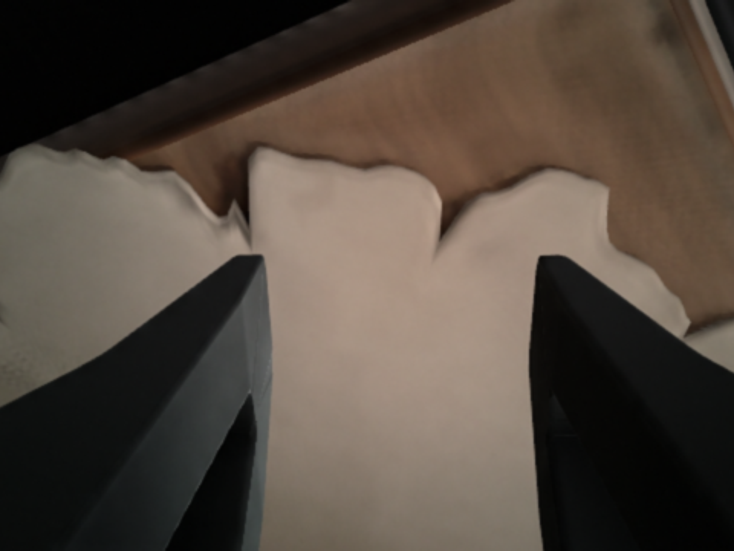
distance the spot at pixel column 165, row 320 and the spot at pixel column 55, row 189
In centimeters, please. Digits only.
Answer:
11.2
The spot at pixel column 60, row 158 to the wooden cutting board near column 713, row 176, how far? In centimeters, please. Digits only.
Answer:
10.5
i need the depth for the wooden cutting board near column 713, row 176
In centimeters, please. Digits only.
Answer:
17.6
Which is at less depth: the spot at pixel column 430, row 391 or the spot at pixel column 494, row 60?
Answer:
spot at pixel column 494, row 60
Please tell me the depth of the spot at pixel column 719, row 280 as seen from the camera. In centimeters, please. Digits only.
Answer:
19.0
